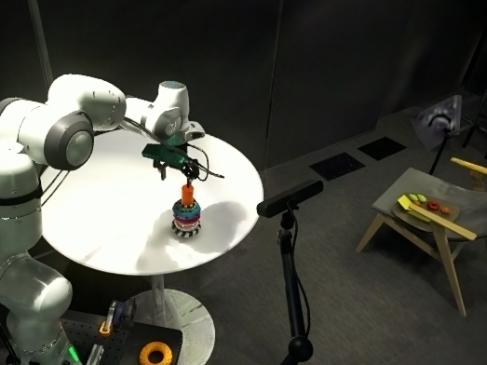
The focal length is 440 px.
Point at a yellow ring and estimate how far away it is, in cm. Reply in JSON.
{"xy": [164, 350], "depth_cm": 120.6}
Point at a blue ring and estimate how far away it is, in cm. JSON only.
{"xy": [181, 213], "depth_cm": 148.1}
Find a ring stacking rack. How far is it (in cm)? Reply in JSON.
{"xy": [178, 233], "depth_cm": 153.2}
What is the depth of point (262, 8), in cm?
270.6
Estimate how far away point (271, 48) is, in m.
2.92
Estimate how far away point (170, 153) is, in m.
1.24
